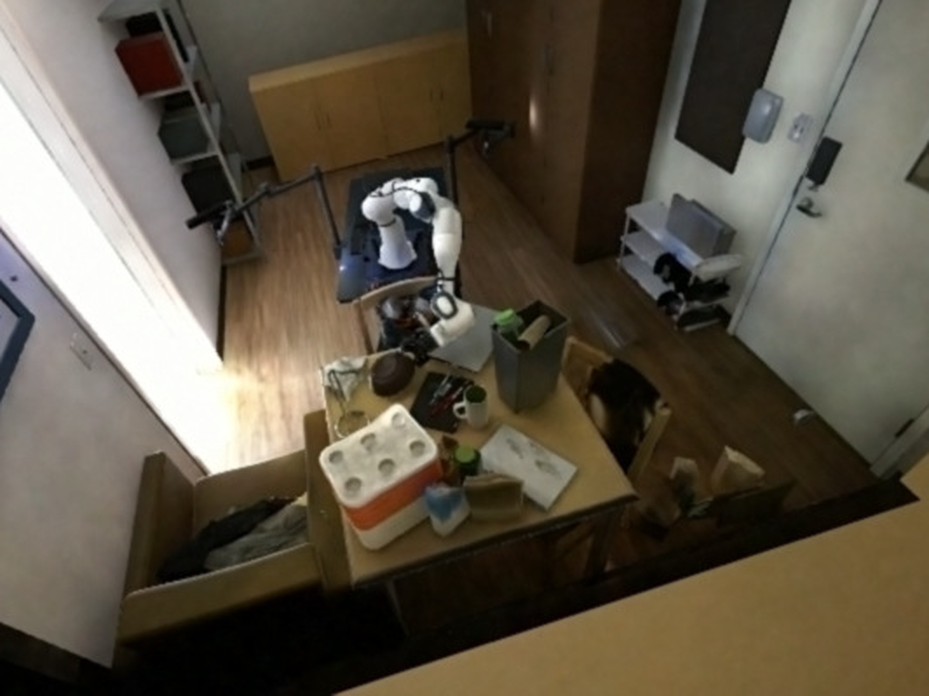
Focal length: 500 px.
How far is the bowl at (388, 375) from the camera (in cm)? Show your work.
True size ~ 19.4 cm
Edges: (373, 391), (408, 356)
Size in pixels = sqrt((408 - 373)**2 + (391 - 356)**2) = 49 px
Depth = focal length * true size / size in pixels = 500 * 19.4 / 49 = 198.0 cm
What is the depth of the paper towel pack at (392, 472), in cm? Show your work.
True size ~ 30.7 cm
Edges: (340, 506), (435, 445)
Size in pixels = sqrt((435 - 340)**2 + (506 - 445)**2) = 113 px
Depth = focal length * true size / size in pixels = 500 * 30.7 / 113 = 135.8 cm
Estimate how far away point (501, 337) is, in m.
1.592
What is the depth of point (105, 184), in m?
2.353
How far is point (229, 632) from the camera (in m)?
1.489
